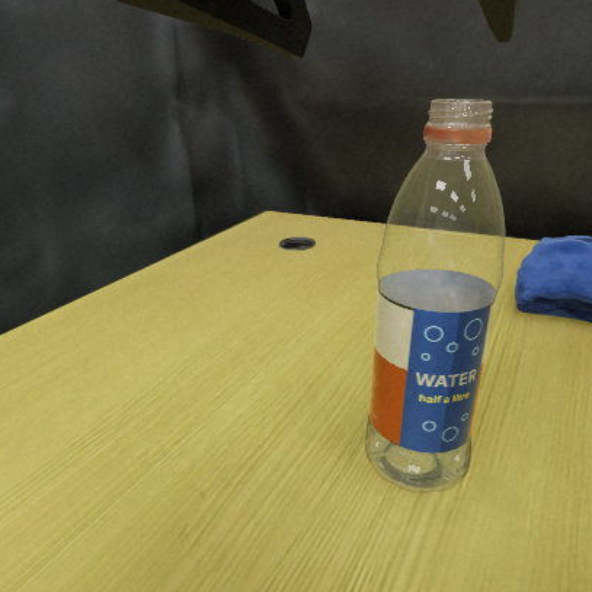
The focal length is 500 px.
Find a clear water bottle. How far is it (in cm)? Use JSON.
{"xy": [438, 210], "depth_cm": 23.5}
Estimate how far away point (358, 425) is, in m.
0.36
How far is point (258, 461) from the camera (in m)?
0.33
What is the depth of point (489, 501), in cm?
29.3
